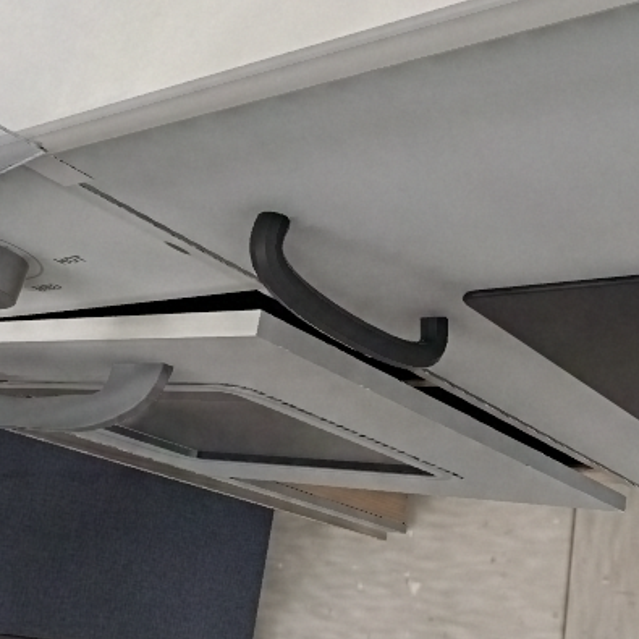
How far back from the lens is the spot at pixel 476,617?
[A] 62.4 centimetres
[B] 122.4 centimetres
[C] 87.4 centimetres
[C] 87.4 centimetres

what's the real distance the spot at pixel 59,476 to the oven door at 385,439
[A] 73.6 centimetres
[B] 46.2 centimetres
[B] 46.2 centimetres

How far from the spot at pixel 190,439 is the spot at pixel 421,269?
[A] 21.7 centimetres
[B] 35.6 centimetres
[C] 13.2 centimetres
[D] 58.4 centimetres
[B] 35.6 centimetres

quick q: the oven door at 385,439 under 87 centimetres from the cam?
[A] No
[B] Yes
[B] Yes

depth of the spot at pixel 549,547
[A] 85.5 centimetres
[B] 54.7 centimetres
[A] 85.5 centimetres

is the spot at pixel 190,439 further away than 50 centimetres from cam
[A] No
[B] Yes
[B] Yes

